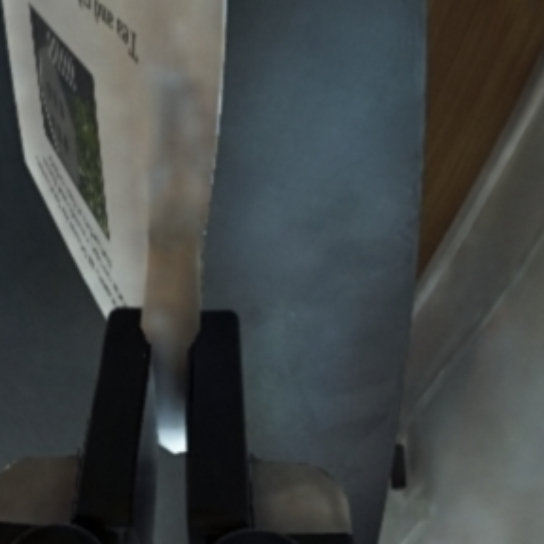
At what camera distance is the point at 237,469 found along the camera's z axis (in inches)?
2.89

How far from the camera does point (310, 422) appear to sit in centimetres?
48.8

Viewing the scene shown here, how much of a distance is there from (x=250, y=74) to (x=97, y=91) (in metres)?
0.181

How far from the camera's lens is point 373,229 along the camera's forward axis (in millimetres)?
366

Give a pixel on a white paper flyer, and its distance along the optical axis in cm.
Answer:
[84,36], 12.4 cm

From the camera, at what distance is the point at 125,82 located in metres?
0.106

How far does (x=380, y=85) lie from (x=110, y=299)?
193mm

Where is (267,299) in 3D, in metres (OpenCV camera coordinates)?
(-0.003, 0.017, 0.396)

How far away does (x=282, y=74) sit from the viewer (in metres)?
0.297

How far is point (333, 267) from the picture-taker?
0.382 metres

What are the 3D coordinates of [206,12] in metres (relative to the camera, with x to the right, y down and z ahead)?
(-0.008, -0.033, 0.075)

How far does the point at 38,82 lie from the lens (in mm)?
183

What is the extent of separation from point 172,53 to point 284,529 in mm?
65

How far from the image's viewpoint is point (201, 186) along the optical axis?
8.6cm

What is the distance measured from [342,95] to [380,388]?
0.242m
